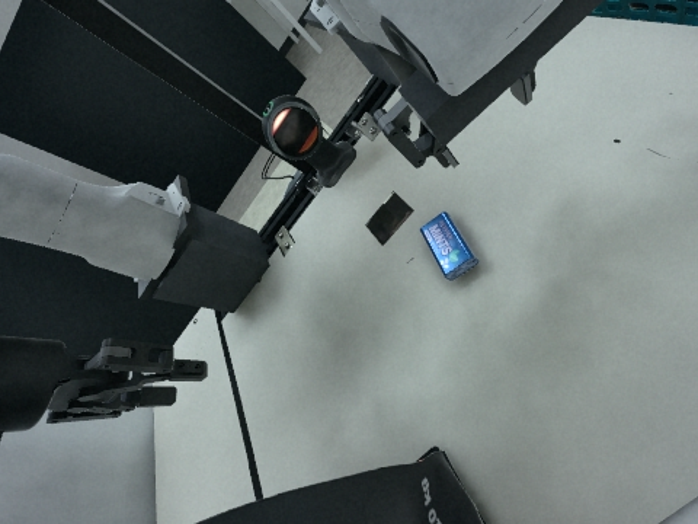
What is the direct line distance between the round black barcode scanner seen at <281, 118> and the point at <374, 422>?
(A) 46.3 cm (B) 65.5 cm

(A)

For this image, determine the depth of the point at <480, 172>.
(A) 38.2 cm (B) 17.2 cm (C) 25.6 cm (D) 57.0 cm

(A)

Please identify which of the round black barcode scanner seen at <281, 118> and the point at <636, 197> is nearest the camera.
(A) the point at <636, 197> (B) the round black barcode scanner seen at <281, 118>

(A)

So which is further, the point at <519, 214> or the point at <646, 422>?
(A) the point at <519, 214> (B) the point at <646, 422>

(A)

